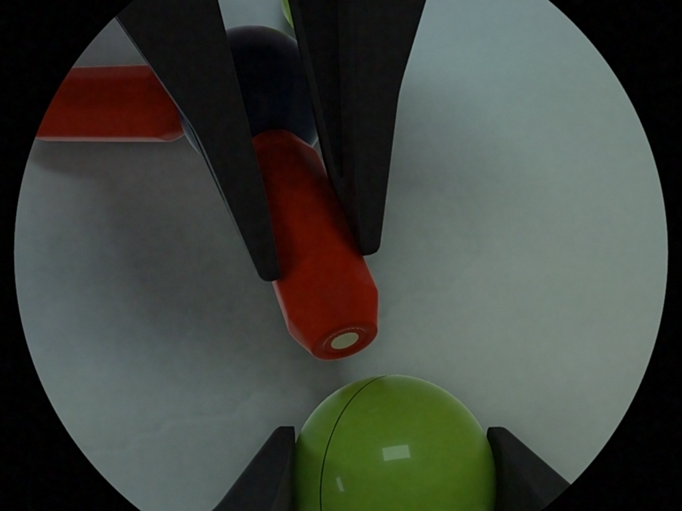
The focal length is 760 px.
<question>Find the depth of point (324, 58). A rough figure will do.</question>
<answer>6 in.</answer>
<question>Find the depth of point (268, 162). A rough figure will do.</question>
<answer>6 in.</answer>
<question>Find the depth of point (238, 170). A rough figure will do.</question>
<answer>5 in.</answer>
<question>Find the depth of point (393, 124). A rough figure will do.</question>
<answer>5 in.</answer>
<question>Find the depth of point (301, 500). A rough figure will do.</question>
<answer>5 in.</answer>
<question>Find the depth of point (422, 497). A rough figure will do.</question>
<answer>4 in.</answer>
